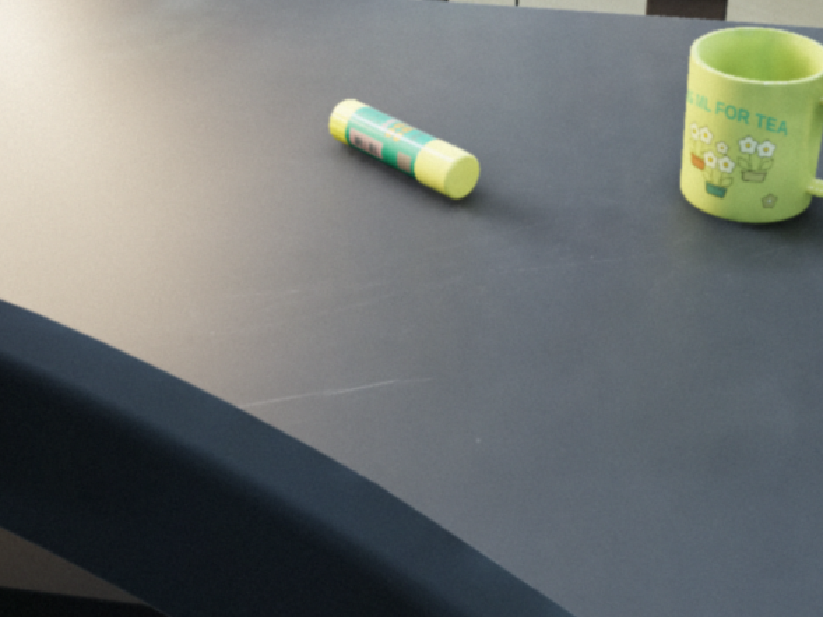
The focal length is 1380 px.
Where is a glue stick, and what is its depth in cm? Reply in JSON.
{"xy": [383, 133], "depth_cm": 89.3}
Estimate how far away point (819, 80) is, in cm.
81.3
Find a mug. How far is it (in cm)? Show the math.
Pixel: (748, 70)
Edge pixels: (776, 221), (790, 32)
Apparent size = √((790 - 776)² + (221 - 32)²) = 190 px
True size ≈ 12.1 cm
Distance = focal length × true size / apparent size = 1380 × 12.1 / 190 = 87.9 cm
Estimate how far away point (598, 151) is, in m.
0.933
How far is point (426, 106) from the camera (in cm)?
98.9
